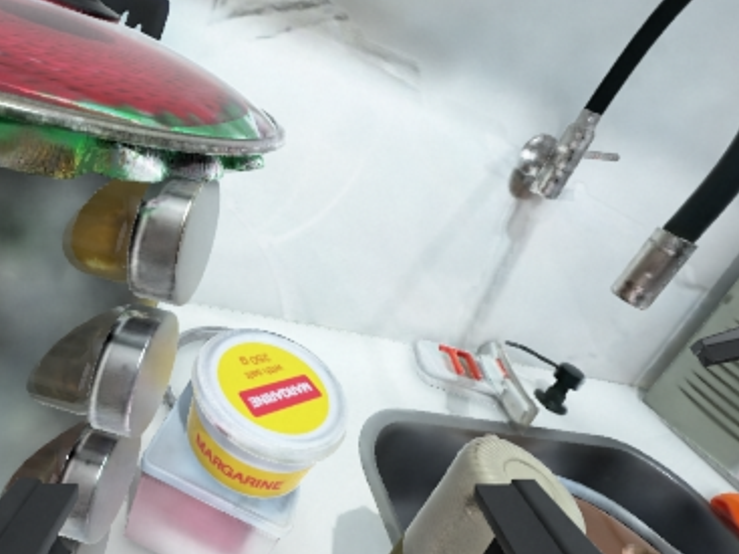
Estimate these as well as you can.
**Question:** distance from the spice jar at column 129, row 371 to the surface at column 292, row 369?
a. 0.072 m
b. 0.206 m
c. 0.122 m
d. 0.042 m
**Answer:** b. 0.206 m

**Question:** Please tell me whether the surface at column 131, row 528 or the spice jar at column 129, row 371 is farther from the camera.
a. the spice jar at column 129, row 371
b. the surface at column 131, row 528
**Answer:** b. the surface at column 131, row 528

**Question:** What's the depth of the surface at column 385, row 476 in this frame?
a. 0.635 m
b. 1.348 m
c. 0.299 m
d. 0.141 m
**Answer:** a. 0.635 m

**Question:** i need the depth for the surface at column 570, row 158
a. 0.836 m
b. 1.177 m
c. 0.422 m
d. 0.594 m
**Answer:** d. 0.594 m

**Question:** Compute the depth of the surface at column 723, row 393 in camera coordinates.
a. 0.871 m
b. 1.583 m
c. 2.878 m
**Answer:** a. 0.871 m

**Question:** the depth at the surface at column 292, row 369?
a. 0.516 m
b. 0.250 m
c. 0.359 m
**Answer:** c. 0.359 m

